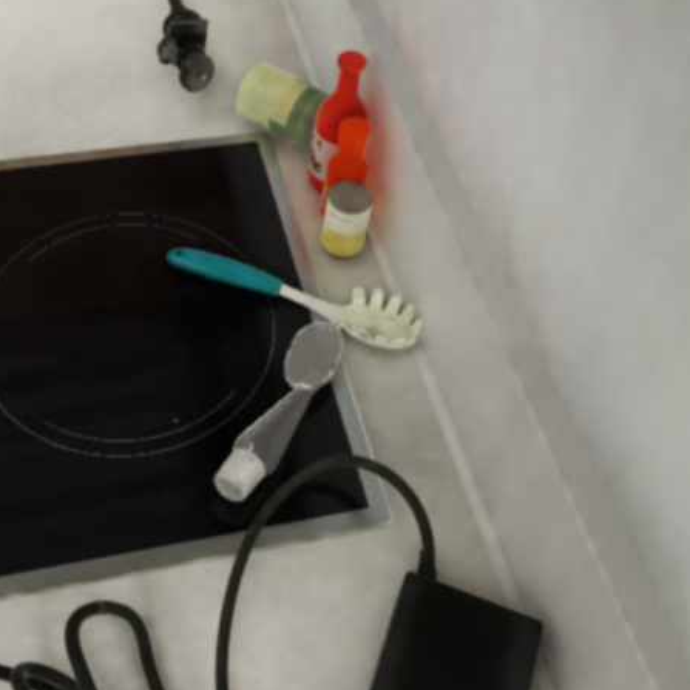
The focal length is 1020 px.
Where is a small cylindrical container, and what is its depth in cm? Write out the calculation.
Pixel: (348, 209)
Endpoints: (338, 259), (353, 182)
Size in pixels = √((353 − 338)² + (259 − 182)²) = 78 px
Real size ≈ 5.1 cm
Distance from the camera = focal length × real size / size in pixels = 1020 × 5.1 / 78 = 66.7 cm
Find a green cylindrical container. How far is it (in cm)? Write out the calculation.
Pixel: (278, 108)
Endpoints: (268, 128), (294, 76)
Size in pixels = √((294 − 268)² + (128 − 76)²) = 58 px
Real size ≈ 4.0 cm
Distance from the camera = focal length × real size / size in pixels = 1020 × 4.0 / 58 = 70.3 cm
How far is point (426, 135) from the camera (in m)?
0.595
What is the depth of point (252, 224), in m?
0.668
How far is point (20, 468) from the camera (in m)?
0.545
